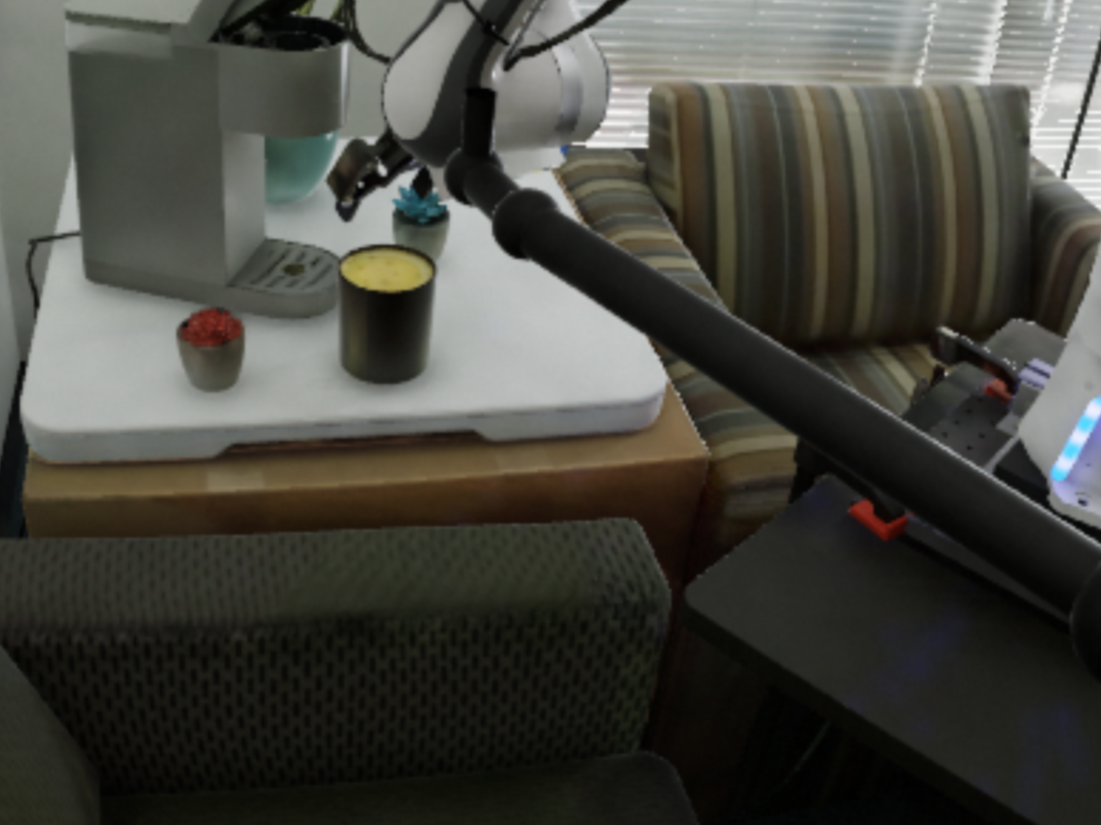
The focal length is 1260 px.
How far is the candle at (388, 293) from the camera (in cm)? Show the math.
Actual span ≈ 12.9 cm
Edge pixels: (388, 244), (388, 384)
Span in pixels = 384 - 244 = 140 px
Distance = focal length * actual span / span in pixels = 1260 * 12.9 / 140 = 116.1 cm
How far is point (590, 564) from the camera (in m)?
1.019
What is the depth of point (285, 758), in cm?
100.9
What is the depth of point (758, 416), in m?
1.215
